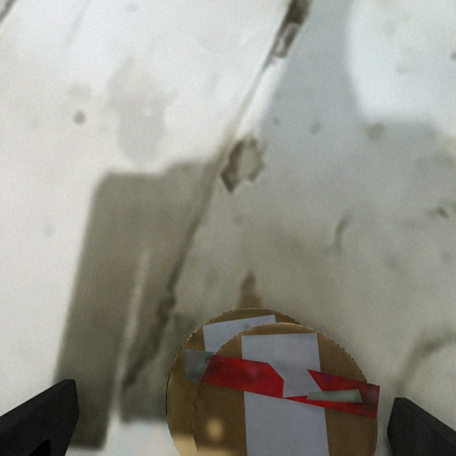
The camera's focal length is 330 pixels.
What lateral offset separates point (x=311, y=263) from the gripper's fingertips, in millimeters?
Right by 27 millimeters.
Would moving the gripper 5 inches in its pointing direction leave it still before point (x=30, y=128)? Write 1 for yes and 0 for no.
0
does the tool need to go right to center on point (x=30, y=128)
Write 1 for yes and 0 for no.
0
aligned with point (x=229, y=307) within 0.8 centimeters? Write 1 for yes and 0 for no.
0
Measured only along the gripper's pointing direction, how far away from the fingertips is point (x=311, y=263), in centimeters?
2.9 centimeters.
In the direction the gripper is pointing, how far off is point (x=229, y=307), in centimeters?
2.2 centimeters.
